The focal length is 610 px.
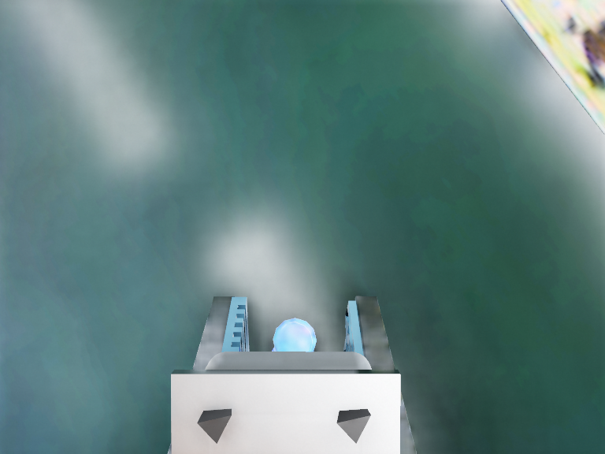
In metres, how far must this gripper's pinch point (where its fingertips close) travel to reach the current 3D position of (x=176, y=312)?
0.041

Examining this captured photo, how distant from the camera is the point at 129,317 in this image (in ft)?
0.620

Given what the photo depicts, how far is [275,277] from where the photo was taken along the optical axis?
0.625 feet

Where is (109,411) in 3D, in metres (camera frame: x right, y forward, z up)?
(-0.058, 0.185, -0.055)

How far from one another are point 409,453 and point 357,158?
10.2cm

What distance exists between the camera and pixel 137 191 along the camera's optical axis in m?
0.195

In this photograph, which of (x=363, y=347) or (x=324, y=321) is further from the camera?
(x=324, y=321)

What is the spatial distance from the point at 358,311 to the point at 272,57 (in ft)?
0.300

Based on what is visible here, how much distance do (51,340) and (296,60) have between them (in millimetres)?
118

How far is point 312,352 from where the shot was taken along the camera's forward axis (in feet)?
0.291

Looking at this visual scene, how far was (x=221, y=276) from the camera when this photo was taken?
19.1cm

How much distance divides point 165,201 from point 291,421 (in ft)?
0.436

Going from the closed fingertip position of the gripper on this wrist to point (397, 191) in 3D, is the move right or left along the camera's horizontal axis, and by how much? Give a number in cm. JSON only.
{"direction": "right", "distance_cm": 3.2}

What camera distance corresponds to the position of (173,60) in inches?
7.94

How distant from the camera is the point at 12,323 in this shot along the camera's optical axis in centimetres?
18.9

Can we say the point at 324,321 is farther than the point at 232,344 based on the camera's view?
Yes

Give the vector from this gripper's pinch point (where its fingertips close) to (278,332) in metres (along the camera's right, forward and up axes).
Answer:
(-0.005, 0.012, -0.002)

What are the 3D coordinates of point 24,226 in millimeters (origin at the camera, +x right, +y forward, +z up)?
(-88, 193, 0)

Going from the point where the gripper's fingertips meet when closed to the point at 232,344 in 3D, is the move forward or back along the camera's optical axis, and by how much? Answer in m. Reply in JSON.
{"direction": "back", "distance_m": 0.023}

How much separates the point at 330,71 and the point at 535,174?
0.074m

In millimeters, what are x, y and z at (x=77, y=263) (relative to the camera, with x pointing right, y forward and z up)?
(-70, 191, -11)

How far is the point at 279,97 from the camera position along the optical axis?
7.85 inches

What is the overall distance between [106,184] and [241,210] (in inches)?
1.73

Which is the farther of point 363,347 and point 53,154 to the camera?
point 53,154

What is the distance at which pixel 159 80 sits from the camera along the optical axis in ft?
0.658
